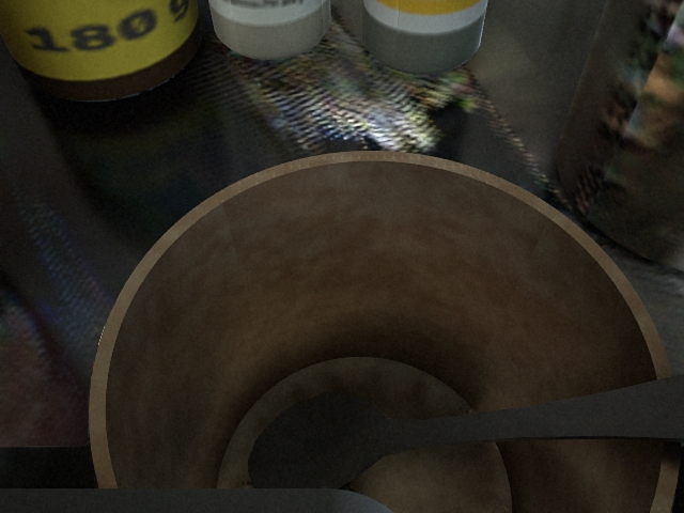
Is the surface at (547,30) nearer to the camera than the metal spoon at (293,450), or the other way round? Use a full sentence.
Between the surface at (547,30) and the metal spoon at (293,450), the nearer to the camera turns out to be the metal spoon at (293,450).

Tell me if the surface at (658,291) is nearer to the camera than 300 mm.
yes

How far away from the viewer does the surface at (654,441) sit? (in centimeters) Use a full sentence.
The distance between the lens and the surface at (654,441) is 8.3 cm.

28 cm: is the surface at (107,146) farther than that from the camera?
no

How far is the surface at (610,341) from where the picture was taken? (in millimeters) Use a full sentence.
Looking through the camera, the surface at (610,341) is about 98 mm away.

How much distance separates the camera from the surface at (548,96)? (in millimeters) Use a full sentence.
Seen from the camera, the surface at (548,96) lies at a depth of 222 mm.

